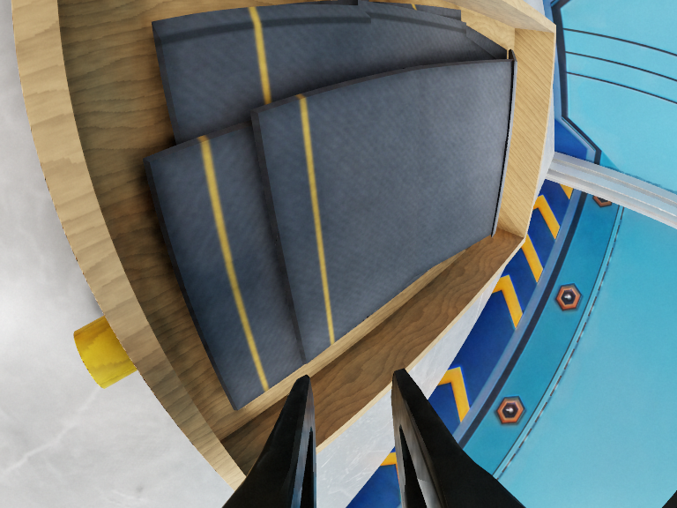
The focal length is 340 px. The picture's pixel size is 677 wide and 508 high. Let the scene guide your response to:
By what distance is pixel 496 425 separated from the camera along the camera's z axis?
42.4cm

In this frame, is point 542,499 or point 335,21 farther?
point 542,499

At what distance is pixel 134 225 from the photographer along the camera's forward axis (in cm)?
8.7

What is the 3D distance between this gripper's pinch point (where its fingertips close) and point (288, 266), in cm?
4.5

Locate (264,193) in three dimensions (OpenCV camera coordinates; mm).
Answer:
(-22, -18, 99)

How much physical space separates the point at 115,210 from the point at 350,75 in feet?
0.297

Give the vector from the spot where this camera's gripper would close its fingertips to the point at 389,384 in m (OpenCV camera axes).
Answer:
(0.024, 0.032, 0.081)

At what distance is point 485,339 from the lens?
1.602 feet

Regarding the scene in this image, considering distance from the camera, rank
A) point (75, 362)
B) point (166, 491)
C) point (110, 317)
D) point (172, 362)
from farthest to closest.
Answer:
point (166, 491), point (172, 362), point (75, 362), point (110, 317)

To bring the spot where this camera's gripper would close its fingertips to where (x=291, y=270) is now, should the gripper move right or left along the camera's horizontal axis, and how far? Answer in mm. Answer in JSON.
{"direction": "left", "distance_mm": 20}

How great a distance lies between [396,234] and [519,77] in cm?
20.4

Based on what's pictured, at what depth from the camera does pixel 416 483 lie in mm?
75

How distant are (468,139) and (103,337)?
175 mm

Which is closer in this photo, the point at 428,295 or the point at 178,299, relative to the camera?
the point at 178,299

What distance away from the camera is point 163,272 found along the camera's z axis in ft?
0.327

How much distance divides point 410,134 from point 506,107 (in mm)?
79

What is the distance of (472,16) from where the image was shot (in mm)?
166

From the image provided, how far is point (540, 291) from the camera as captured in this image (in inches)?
18.44

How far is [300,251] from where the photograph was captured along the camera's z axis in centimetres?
11.6

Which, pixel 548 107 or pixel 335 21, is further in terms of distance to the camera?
pixel 548 107

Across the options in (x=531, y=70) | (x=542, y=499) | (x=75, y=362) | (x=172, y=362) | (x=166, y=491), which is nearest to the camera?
(x=75, y=362)

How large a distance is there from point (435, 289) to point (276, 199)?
17.3 cm

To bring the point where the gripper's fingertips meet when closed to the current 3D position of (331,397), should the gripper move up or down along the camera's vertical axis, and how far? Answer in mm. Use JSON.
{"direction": "down", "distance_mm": 36}

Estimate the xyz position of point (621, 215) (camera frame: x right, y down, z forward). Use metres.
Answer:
(0.471, -0.064, 0.429)

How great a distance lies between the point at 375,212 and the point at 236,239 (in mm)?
61

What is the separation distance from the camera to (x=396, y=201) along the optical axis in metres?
0.147

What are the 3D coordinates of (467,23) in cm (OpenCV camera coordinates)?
(7.9, -14.1, 16.6)
